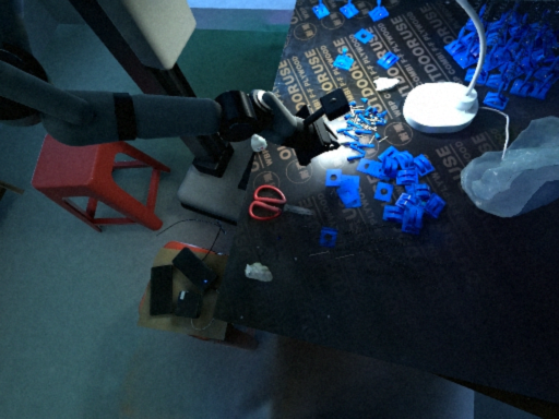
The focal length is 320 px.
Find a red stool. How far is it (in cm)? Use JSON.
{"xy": [54, 180], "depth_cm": 126.7}
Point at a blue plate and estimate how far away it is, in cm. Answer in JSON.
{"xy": [353, 199], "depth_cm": 69.2}
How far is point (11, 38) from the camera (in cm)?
35.5
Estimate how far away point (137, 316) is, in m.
1.515
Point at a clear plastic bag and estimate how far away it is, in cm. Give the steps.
Pixel: (527, 171)
Edge pixels: (507, 148), (544, 205)
Size in the image = √((544 − 507)² + (205 − 148)²) = 68 px
Physical size ≈ 12.1 cm
Depth = focal length × physical size / size in the image = 320 × 12.1 / 68 = 56.9 cm
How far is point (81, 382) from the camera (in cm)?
145.2
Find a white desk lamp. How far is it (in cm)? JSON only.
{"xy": [452, 115], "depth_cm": 70.1}
